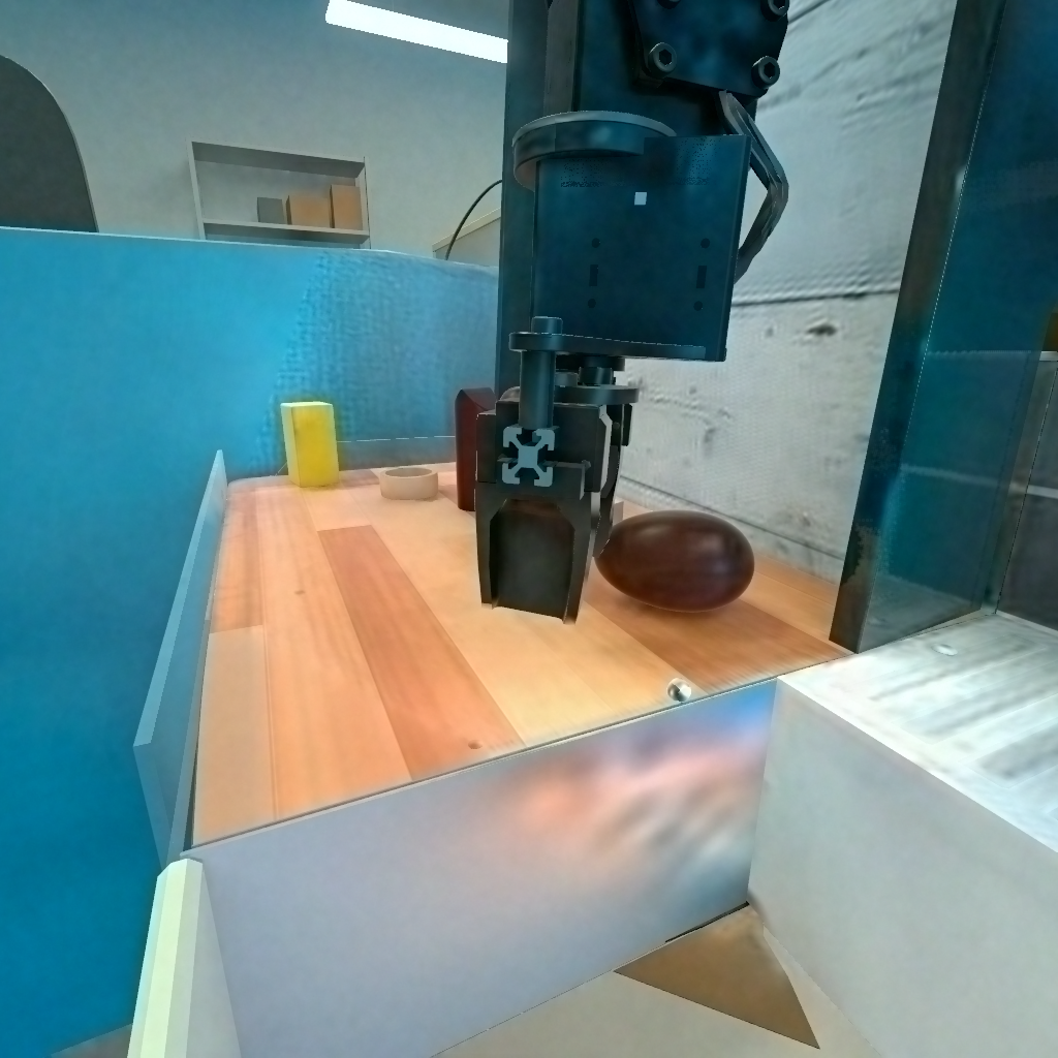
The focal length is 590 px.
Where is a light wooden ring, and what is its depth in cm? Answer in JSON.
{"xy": [422, 480], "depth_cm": 40.2}
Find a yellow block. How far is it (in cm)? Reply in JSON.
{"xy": [314, 466], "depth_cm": 43.6}
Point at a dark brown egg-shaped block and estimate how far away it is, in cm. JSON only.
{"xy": [692, 573], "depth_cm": 21.1}
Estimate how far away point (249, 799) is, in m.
0.14
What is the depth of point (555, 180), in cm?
13.1
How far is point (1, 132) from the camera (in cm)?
102.1
